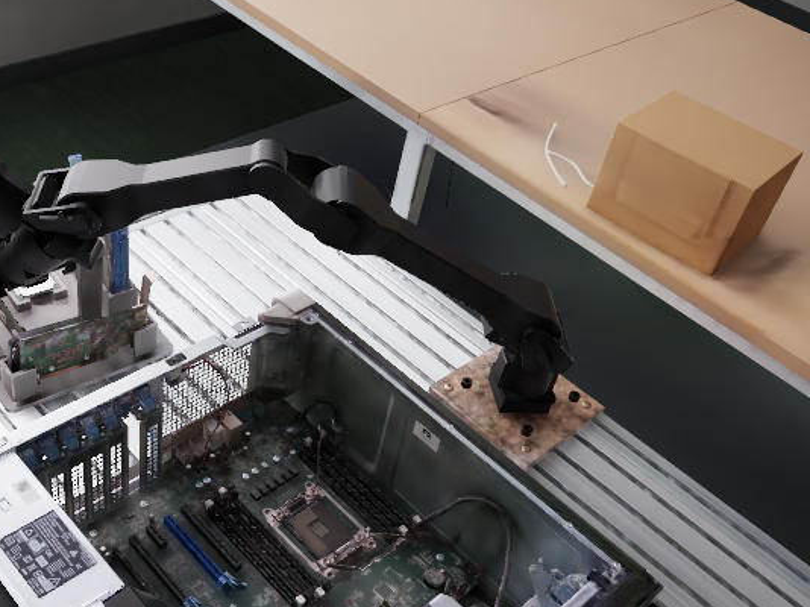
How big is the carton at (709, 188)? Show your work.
Actual span ≈ 30.1 cm
Edge pixels: (612, 136), (767, 220)
Span in pixels = √((767 - 612)² + (220 - 136)²) = 176 px
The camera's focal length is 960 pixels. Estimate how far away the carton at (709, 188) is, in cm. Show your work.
Depth = focal length × actual span / span in pixels = 960 × 30.1 / 176 = 164.2 cm
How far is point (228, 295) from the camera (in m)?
1.246
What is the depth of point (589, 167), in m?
1.760
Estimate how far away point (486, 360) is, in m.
1.200
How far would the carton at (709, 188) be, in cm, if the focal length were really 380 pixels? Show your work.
Depth = focal length × actual span / span in pixels = 380 × 30.1 / 176 = 65.0 cm
